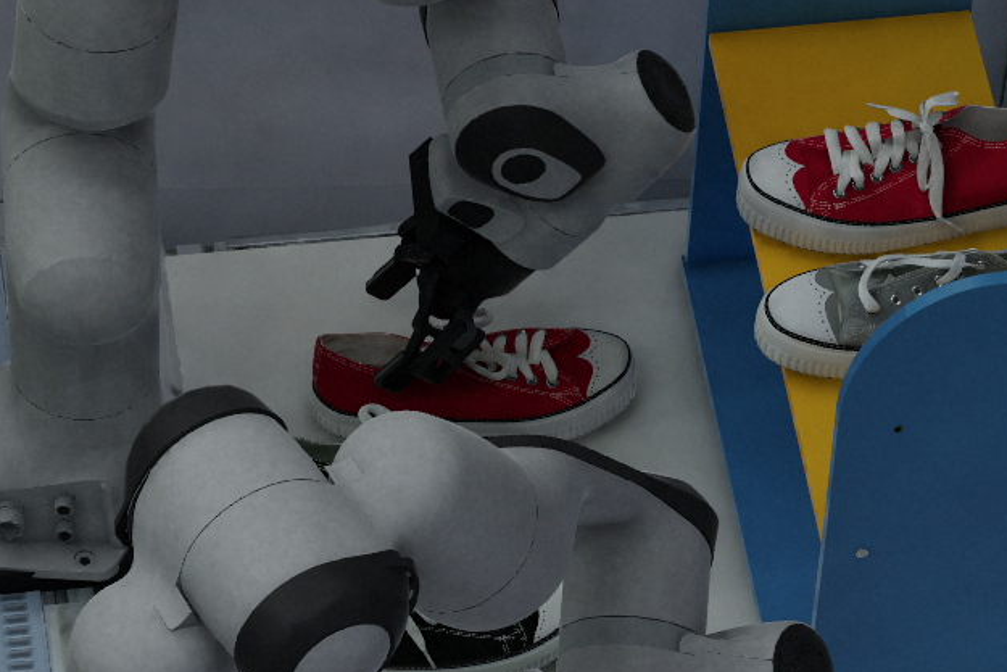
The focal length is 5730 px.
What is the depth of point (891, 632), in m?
4.044
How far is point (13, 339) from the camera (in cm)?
416.0
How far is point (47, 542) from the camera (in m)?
4.275
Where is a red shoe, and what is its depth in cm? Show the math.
Location: (961, 147)
Edges: (888, 106), (908, 246)
Apparent size = √((908 - 888)² + (246 - 106)²) = 141 px
Actual size ≈ 10.1 cm
Depth = focal length × actual size / apparent size = 5730 × 10.1 / 141 = 410.4 cm
